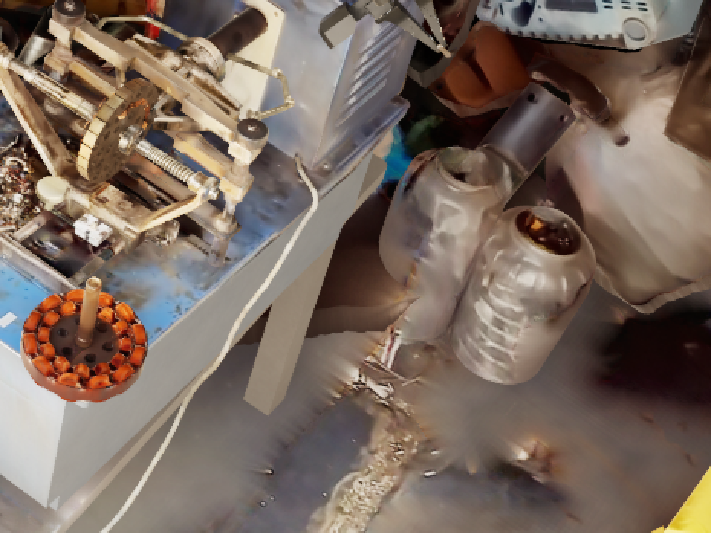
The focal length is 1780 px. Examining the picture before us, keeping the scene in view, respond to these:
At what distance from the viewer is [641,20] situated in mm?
2880

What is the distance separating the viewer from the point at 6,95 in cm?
195.2

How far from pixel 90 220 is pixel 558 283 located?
1120mm

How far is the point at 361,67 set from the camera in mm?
2096

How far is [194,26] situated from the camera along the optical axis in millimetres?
2133

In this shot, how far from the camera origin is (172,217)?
191.7 cm

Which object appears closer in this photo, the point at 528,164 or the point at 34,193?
the point at 34,193

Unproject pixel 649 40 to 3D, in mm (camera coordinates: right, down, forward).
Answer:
(480, -370, 2899)

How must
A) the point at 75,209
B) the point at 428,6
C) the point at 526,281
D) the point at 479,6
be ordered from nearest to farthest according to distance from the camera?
1. the point at 428,6
2. the point at 75,209
3. the point at 526,281
4. the point at 479,6

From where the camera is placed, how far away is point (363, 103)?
7.133 feet

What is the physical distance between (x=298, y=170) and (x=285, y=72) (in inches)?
4.92

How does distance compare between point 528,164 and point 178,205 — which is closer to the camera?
point 178,205

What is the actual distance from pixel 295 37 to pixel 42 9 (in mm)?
899

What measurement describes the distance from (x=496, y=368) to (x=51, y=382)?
136.5cm

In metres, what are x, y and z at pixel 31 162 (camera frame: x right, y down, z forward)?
(-0.373, -0.120, 2.056)

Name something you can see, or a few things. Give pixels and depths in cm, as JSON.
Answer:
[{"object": "round disc", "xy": [113, 135], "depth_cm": 188.1}, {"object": "translucent plastic bottle", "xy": [532, 277], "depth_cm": 289.6}, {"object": "grey metal cylinder", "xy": [519, 155], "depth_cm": 294.3}, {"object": "wound copper stator", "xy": [78, 336], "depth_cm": 185.2}]

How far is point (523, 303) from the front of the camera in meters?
2.926

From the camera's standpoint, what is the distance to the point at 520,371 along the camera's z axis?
3.080 meters
